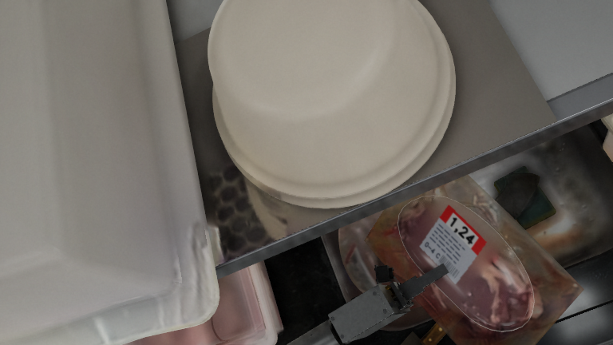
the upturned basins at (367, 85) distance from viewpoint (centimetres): 31.6
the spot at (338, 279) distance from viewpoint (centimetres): 103.3
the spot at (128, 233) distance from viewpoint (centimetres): 36.5
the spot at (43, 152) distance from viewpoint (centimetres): 33.1
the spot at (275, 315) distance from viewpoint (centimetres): 99.4
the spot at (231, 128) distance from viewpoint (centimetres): 37.9
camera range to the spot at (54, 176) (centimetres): 32.8
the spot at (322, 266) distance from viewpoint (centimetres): 103.1
